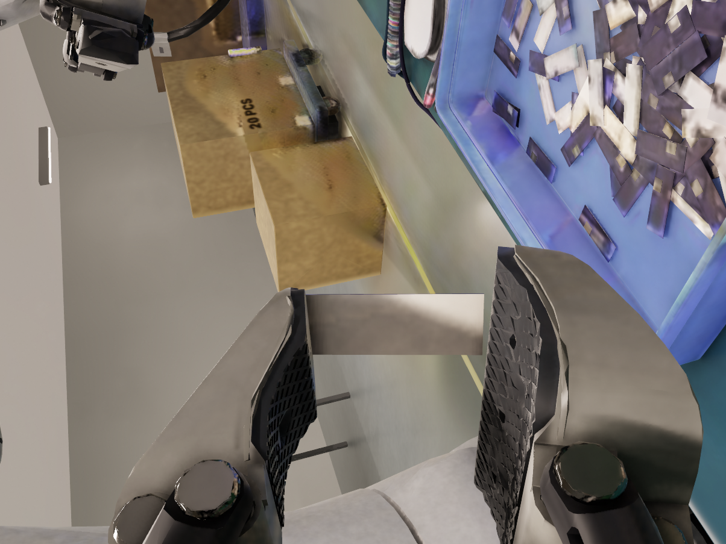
(1) So is the surface at 581,182 further from the camera than 20 cm, would you say? Reply YES or NO.
Solution: YES.
(2) How far away from the viewer does the thin flat rectangle at pixel 424,335 sit? Roughly is fine. Answer in a sentence.
Solution: The camera is 13 cm from the thin flat rectangle at pixel 424,335.
(3) Now find how far the dark purple rectangular tile at pixel 609,140 is from the thin flat rectangle at pixel 424,335. Roughly is fine. Tell me briefly.
Solution: Somewhere around 26 cm.
(4) Less than 60 cm from the camera: is that where the dark purple rectangular tile at pixel 609,140 is? Reply YES or NO.
Solution: YES.
(5) I need to know which is nearer the camera, the surface at 638,397 or the surface at 649,284. Answer in a sentence.
Solution: The surface at 638,397 is the nearer one.
